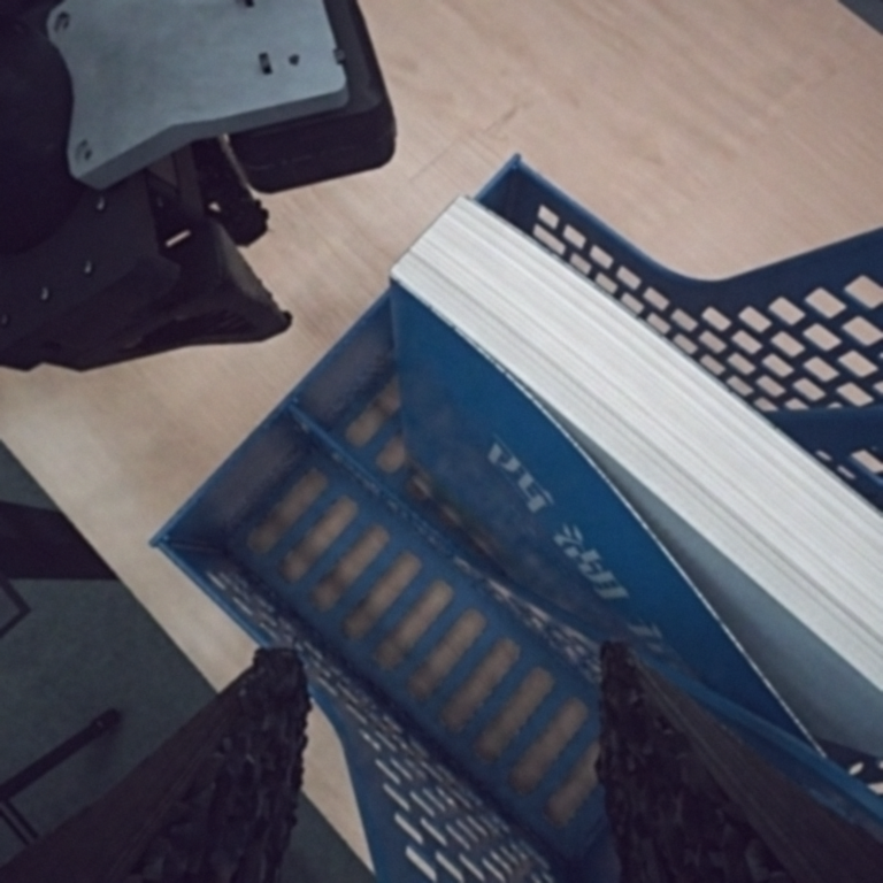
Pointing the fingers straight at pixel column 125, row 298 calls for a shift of 8.1 cm to the left and 3.1 cm up.
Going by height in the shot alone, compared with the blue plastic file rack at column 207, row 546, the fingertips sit lower.
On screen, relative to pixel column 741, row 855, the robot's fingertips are higher.
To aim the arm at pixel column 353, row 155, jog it 2.4 cm to the left and 6.4 cm up.
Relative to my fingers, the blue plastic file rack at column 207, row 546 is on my left.
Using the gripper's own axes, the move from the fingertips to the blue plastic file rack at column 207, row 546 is 12.2 cm to the left, 12.5 cm down and 21.7 cm forward.
